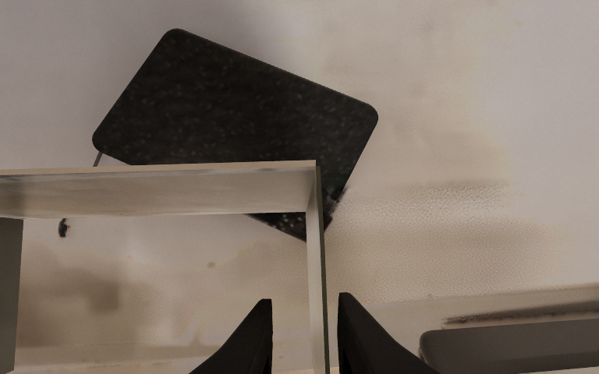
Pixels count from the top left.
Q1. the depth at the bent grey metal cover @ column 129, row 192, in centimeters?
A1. 14.4cm

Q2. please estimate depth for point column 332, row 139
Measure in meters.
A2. 0.475m

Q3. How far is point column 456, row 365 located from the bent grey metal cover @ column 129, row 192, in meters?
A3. 0.256m

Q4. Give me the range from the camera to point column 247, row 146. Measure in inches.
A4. 18.5in

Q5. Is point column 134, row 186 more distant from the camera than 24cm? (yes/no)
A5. no

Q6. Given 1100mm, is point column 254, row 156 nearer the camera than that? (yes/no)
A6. yes

